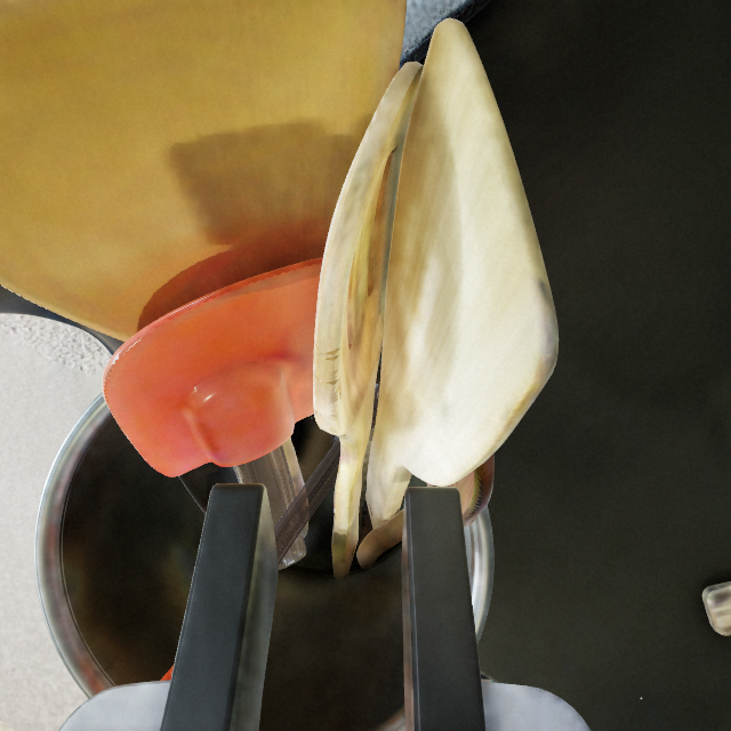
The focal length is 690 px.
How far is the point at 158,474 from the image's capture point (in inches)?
12.04

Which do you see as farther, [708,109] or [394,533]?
[708,109]

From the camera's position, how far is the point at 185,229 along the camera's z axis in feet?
0.475

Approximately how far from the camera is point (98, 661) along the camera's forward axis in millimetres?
226

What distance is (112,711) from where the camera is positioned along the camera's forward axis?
2.86 inches

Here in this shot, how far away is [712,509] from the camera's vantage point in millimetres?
363

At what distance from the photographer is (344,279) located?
4.13 inches

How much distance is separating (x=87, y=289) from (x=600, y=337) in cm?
28.1

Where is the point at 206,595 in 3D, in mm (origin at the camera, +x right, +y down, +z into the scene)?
(-18, 27, 80)

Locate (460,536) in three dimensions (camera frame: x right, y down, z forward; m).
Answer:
(0.012, 0.022, 0.087)

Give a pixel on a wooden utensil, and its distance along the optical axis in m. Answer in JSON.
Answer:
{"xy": [458, 342], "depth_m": 0.115}

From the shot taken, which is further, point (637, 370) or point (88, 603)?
point (637, 370)

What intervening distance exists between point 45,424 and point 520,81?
1035 mm

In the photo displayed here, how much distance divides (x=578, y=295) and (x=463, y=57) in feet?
0.942

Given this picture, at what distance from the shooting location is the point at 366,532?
37.1 centimetres

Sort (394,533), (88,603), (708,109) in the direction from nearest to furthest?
(88,603) → (394,533) → (708,109)

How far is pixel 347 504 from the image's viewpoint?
0.254m

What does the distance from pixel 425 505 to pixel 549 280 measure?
29.2cm
